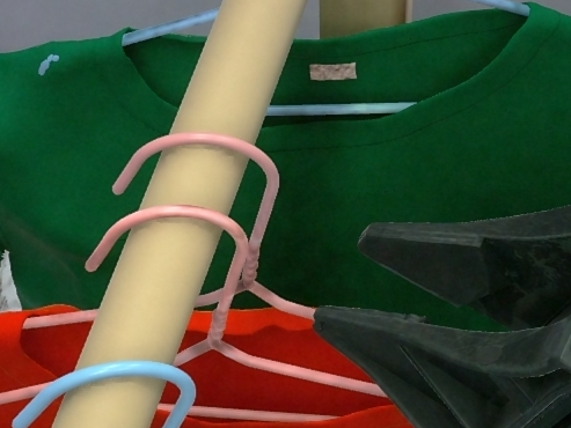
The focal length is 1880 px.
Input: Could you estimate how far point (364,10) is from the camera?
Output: around 95.0 centimetres
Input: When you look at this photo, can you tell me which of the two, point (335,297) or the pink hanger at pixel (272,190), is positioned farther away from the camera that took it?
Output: point (335,297)
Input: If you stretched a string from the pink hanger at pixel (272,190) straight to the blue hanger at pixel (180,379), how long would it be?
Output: around 9.4 centimetres
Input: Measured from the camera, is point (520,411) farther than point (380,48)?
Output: no
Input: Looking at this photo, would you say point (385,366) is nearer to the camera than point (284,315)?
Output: yes
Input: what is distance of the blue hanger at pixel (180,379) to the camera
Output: around 62.9 centimetres
